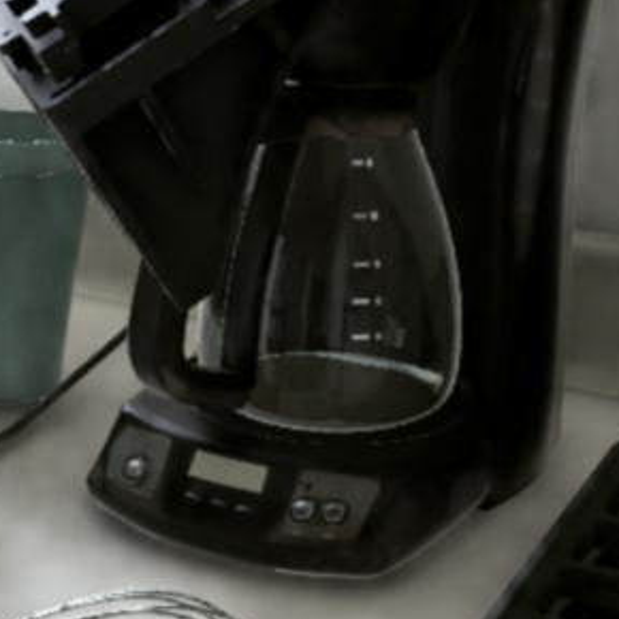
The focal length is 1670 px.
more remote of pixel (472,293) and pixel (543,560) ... pixel (472,293)
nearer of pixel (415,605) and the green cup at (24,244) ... pixel (415,605)
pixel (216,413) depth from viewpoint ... 0.784 meters
